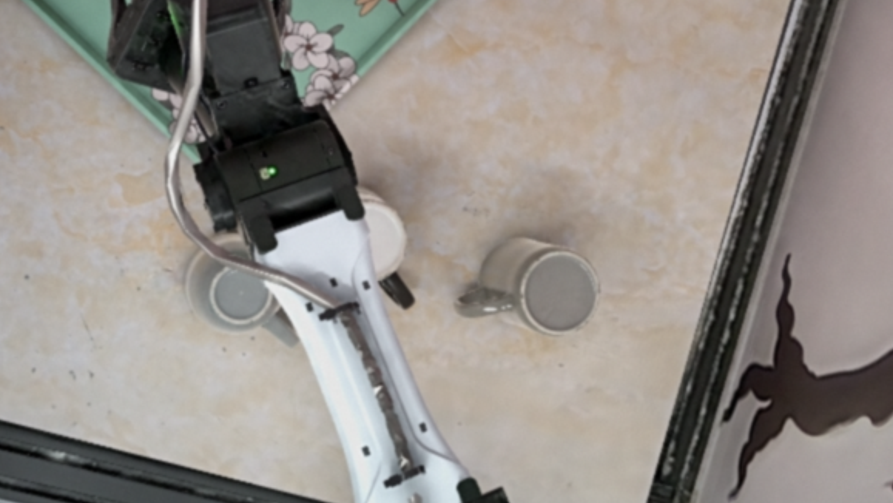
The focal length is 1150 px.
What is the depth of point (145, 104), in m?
0.971
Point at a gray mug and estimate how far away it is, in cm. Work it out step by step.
Position in the image: (523, 297)
Opposite edges: (520, 326), (538, 242)
Size in the image = √((538 - 520)² + (326 - 242)²) = 86 px
True size ≈ 7.5 cm
Distance = focal length · true size / size in the image = 1150 · 7.5 / 86 = 100.3 cm
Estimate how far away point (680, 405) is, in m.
1.191
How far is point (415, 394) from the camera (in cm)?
63.6
